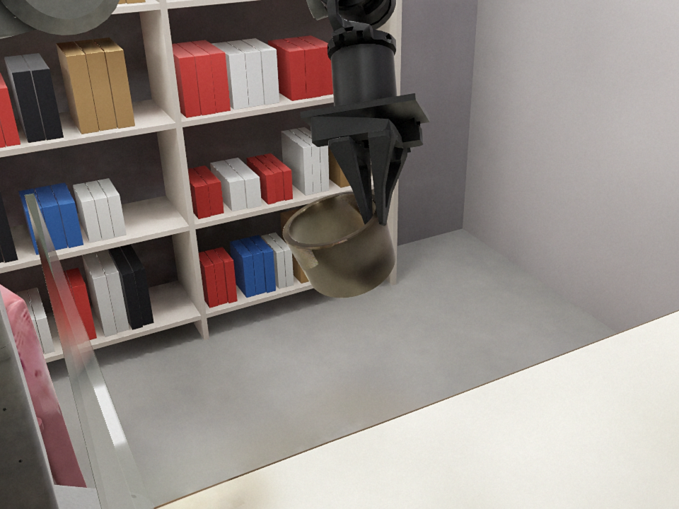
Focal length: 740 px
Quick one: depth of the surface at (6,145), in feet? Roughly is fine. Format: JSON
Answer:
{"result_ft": 7}
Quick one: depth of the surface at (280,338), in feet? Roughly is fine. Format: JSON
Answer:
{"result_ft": 8}
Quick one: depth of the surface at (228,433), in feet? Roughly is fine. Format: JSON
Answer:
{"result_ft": 7}
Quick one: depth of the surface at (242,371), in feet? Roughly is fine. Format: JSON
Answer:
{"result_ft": 8}
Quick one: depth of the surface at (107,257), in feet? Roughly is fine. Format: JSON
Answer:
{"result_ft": 8}
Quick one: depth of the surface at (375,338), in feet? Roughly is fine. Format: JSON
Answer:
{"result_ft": 8}
